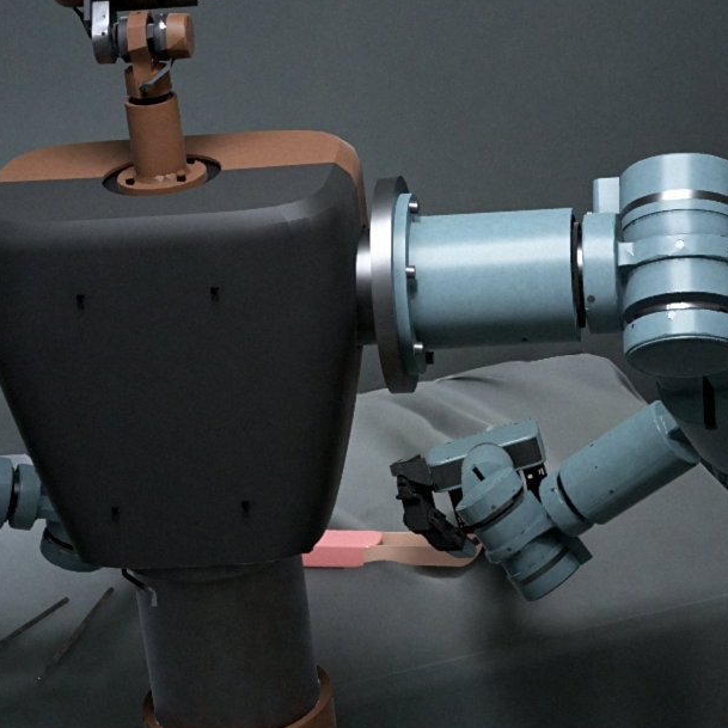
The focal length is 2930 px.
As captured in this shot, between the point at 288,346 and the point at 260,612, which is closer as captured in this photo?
the point at 288,346

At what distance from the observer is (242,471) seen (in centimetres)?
222.1

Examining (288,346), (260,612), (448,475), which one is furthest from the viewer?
(448,475)

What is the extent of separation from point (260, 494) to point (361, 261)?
0.19 metres

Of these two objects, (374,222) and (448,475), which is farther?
(448,475)

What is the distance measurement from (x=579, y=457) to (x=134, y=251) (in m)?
0.53

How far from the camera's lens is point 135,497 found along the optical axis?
2241 millimetres

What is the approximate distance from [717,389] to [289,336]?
0.34 m

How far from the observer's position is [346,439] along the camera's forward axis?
89.75 inches

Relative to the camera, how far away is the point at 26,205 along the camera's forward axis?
2204 mm

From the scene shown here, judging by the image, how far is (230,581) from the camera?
2.30m

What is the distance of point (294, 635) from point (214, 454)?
207 mm

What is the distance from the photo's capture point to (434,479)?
2.73 meters

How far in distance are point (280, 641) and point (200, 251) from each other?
361 millimetres

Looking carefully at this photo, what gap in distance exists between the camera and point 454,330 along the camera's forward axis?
7.245 feet

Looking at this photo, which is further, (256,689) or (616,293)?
(256,689)

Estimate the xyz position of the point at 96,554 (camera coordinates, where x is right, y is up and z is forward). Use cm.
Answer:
(-20.7, -14.7, 227.2)

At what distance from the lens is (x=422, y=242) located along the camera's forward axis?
220.5cm

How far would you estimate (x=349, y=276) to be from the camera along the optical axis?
86.19 inches

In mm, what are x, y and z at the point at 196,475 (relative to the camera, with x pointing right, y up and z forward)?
(-127, -84, 2227)

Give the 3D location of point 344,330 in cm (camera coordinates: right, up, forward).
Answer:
(-1.4, 2.5, 219.3)

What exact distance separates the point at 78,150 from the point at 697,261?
50.0 centimetres

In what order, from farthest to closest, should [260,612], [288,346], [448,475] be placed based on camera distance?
1. [448,475]
2. [260,612]
3. [288,346]
